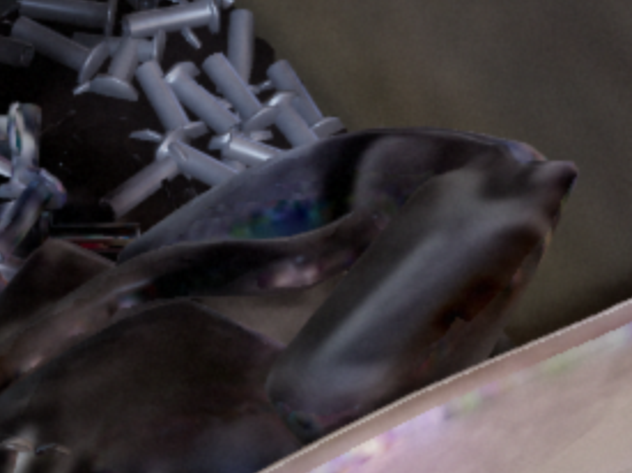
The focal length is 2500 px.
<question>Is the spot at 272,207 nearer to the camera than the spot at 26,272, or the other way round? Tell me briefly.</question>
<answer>Should be the spot at 272,207.</answer>
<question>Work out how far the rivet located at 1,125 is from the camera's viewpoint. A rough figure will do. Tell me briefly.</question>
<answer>Estimated at 57 cm.</answer>
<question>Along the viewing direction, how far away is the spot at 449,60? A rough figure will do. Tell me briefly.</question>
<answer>Around 52 cm.</answer>
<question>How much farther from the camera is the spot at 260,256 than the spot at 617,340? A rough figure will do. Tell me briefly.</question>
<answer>The gap is 9 cm.</answer>
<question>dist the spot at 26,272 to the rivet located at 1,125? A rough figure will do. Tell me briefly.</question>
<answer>Around 4 cm, point to point.</answer>
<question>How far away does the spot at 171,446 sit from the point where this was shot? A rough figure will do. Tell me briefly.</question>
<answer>The spot at 171,446 sits about 51 cm away.</answer>
